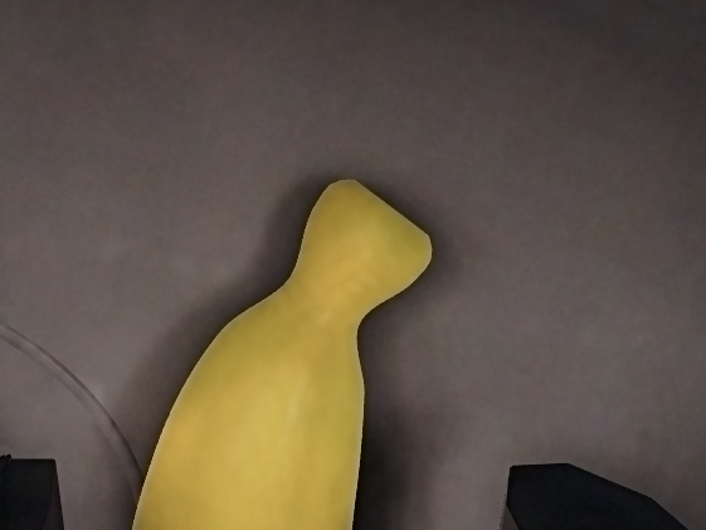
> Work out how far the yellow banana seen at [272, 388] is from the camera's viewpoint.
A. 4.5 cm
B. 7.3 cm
B. 7.3 cm
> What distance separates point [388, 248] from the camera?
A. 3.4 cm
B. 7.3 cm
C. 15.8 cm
B. 7.3 cm
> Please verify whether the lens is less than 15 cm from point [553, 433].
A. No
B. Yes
B. Yes
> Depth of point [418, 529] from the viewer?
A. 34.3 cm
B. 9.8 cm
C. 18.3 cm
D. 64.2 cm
B. 9.8 cm
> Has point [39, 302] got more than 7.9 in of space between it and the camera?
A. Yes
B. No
B. No
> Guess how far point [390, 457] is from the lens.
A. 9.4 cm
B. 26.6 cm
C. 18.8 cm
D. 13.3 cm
A. 9.4 cm
